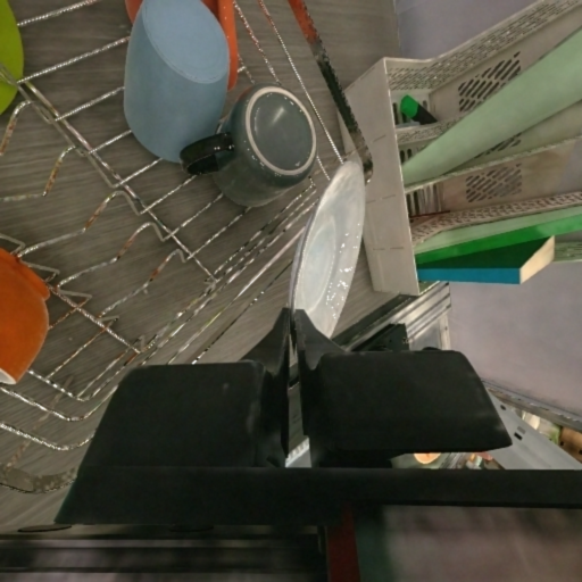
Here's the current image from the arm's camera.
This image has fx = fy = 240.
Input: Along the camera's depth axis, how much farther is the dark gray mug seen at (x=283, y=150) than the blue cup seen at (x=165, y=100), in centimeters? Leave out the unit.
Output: 4.5
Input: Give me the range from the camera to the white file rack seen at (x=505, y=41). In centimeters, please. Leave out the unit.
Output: 35.3
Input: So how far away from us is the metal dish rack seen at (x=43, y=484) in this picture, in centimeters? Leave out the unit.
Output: 15.9
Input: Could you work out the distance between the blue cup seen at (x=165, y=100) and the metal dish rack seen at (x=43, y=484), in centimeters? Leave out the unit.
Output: 27.4
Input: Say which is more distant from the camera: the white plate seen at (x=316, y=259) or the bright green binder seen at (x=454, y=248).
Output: bright green binder
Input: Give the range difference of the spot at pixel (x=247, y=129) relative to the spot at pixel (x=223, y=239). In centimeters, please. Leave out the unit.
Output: -11.6
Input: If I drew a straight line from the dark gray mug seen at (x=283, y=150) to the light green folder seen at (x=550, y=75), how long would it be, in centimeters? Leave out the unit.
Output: 29.8
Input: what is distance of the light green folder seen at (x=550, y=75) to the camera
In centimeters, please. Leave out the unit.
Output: 25.2
